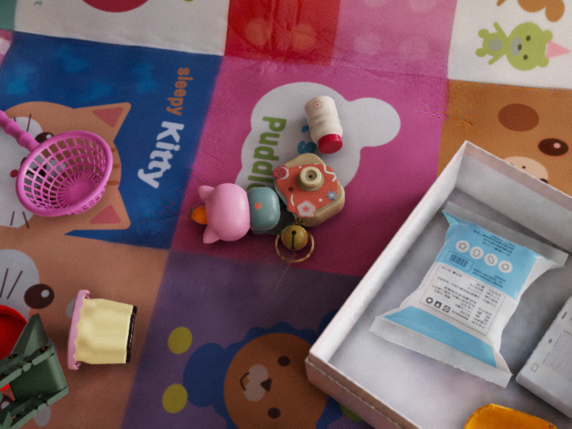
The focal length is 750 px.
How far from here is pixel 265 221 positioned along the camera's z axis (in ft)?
1.891

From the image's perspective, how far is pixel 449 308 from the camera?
50.4cm

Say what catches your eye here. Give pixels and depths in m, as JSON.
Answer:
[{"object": "yellow pudding toy", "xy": [88, 339], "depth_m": 0.520}, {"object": "small white toy bottle", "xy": [320, 108], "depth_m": 0.615}, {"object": "pink plastic toy", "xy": [86, 198], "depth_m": 0.578}]

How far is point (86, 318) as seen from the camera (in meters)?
0.523

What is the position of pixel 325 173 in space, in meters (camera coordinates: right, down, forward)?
(0.031, -0.033, 0.594)

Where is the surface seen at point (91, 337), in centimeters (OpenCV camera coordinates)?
(-13.6, 8.6, 52.1)

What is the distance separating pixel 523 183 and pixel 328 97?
17.7 centimetres

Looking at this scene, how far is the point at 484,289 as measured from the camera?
1.667 ft

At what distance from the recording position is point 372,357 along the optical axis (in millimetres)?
541

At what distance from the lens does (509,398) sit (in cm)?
52.0

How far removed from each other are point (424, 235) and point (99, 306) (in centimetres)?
25.1

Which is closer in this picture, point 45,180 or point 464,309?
point 464,309

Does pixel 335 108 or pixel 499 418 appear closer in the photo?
pixel 499 418

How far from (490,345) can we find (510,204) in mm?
123

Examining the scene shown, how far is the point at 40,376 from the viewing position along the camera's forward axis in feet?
1.533

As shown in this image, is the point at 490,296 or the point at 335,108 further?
the point at 335,108

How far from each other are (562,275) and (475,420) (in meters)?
0.135

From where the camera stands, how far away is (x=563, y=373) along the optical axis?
50.6 cm
